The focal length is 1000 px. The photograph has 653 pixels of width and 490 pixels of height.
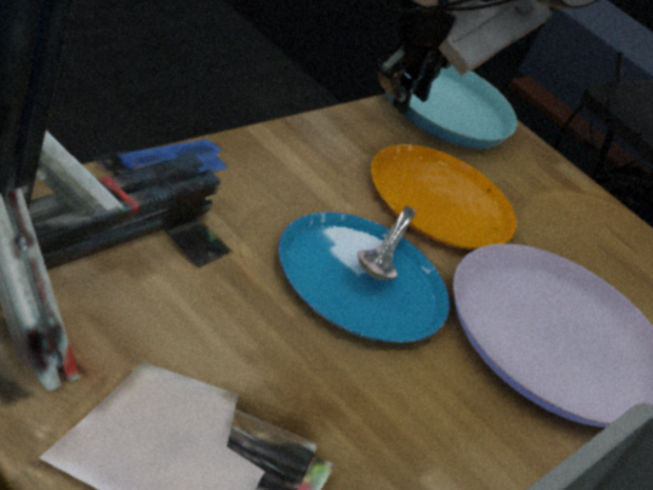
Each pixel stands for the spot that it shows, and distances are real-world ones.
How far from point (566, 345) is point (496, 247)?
129 millimetres

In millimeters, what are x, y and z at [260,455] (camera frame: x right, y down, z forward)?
(-50, 158, 750)

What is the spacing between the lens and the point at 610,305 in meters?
1.10

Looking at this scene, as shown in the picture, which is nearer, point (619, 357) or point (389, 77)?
point (619, 357)

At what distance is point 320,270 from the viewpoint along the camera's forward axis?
95.7 centimetres

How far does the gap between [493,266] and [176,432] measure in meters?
0.46

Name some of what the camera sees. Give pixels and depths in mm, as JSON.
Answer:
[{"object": "silver spoon", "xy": [372, 263], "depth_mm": 987}, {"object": "yellow orange plate", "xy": [425, 177], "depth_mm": 1159}, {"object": "white paper sheet", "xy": [143, 436], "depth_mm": 713}, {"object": "pale plate", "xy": [533, 313], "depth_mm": 1038}]

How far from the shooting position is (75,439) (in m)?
0.70

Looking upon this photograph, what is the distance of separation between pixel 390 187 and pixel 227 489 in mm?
497

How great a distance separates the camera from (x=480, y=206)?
1158 millimetres

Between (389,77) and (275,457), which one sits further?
(389,77)

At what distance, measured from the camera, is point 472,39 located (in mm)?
1045

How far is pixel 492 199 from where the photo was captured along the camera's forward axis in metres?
1.18

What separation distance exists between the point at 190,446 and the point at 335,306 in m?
0.25

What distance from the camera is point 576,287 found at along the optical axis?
110.4cm

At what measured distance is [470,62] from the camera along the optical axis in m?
1.03

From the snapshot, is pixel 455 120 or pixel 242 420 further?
pixel 455 120

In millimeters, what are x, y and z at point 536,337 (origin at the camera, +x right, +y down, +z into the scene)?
(209, 93, 1007)
